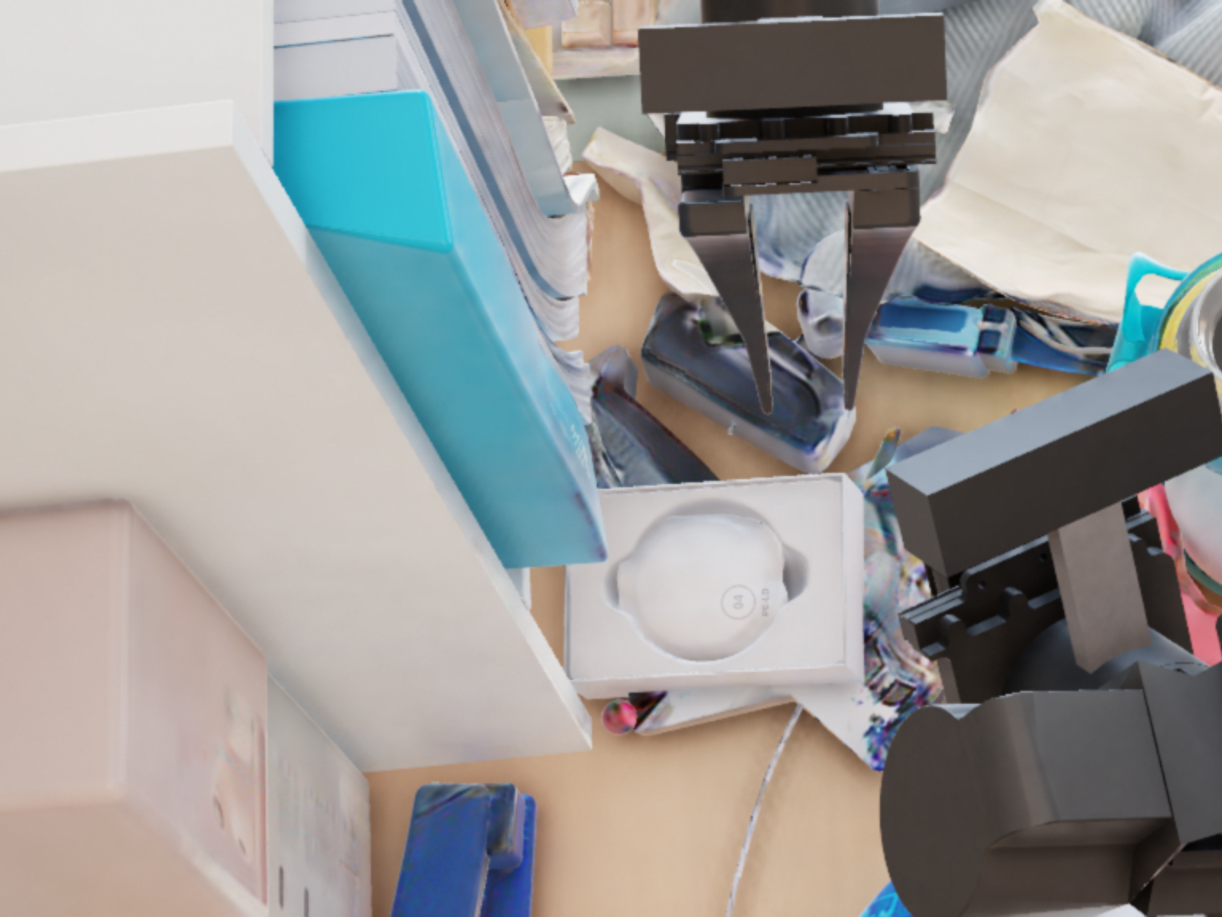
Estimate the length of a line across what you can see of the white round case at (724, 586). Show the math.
Actual size ≈ 6.1 cm
Edge pixels: (619, 593), (782, 583)
Size in pixels = √((782 − 619)² + (593 − 583)²) = 163 px
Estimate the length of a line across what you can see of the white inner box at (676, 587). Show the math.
Actual size ≈ 11.0 cm
Edge pixels: (563, 595), (863, 576)
Size in pixels = √((863 − 563)² + (595 − 576)²) = 301 px
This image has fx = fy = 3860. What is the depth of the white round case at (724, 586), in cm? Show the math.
Depth = focal length × actual size / size in pixels = 3860 × 6.1 / 163 = 144.5 cm
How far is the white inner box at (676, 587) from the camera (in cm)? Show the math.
Depth = focal length × actual size / size in pixels = 3860 × 11.0 / 301 = 141.1 cm
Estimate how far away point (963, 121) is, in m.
1.465
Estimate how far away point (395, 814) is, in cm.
141.8
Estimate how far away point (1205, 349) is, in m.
1.278
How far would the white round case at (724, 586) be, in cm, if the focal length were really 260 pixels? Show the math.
Depth = focal length × actual size / size in pixels = 260 × 6.1 / 163 = 9.7 cm
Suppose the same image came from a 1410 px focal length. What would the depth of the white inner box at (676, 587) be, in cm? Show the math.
Depth = focal length × actual size / size in pixels = 1410 × 11.0 / 301 = 51.5 cm
